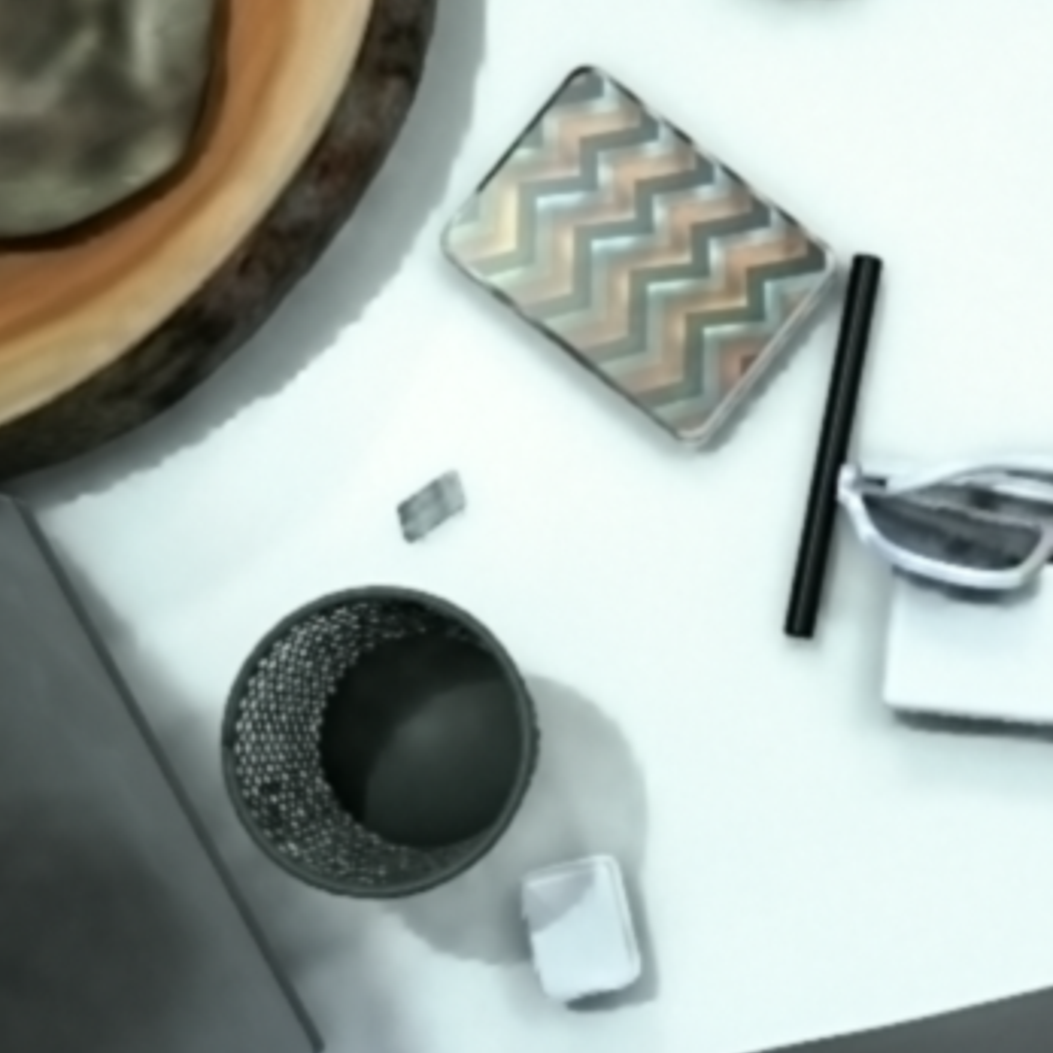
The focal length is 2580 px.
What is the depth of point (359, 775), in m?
0.813
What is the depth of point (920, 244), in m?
0.838
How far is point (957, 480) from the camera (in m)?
0.819
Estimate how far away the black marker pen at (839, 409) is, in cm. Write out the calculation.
True size ≈ 12.4 cm
Opposite edges: (797, 637), (868, 255)
Size in pixels = √((868 − 797)² + (637 − 255)²) = 389 px
Distance = focal length × true size ÷ size in pixels = 2580 × 12.4 ÷ 389 = 82.2 cm
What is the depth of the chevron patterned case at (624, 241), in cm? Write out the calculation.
True size ≈ 10.7 cm
Opposite edges: (507, 150), (771, 357)
Size in pixels = √((771 − 507)² + (357 − 150)²) = 335 px
Distance = focal length × true size ÷ size in pixels = 2580 × 10.7 ÷ 335 = 82.4 cm
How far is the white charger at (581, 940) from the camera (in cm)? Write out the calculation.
True size ≈ 4.1 cm
Opposite edges: (564, 863), (594, 994)
Size in pixels = √((594 − 564)² + (994 − 863)²) = 134 px
Distance = focal length × true size ÷ size in pixels = 2580 × 4.1 ÷ 134 = 78.9 cm
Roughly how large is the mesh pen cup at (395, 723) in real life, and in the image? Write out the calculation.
True size ≈ 8.7 cm
Opposite edges: (264, 855), (488, 631)
Size in pixels = √((488 − 264)² + (855 − 631)²) = 317 px
